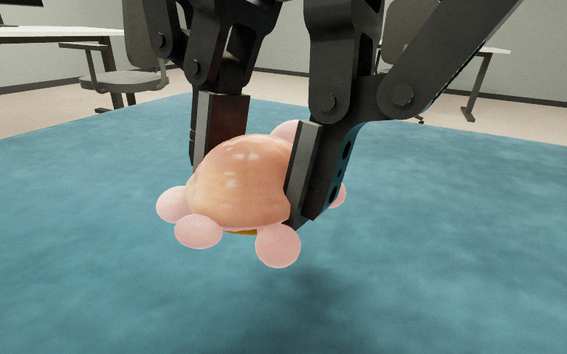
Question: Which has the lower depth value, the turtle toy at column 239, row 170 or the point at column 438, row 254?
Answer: the turtle toy at column 239, row 170

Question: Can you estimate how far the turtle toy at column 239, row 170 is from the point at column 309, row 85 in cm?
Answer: about 3.3 cm

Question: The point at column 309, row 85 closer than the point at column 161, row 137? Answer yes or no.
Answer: yes

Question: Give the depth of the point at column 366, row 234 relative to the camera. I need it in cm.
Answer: about 18.5 cm

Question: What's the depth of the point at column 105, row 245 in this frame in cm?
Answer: about 16.4 cm

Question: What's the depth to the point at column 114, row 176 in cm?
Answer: about 23.5 cm

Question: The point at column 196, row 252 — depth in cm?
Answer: about 16.3 cm

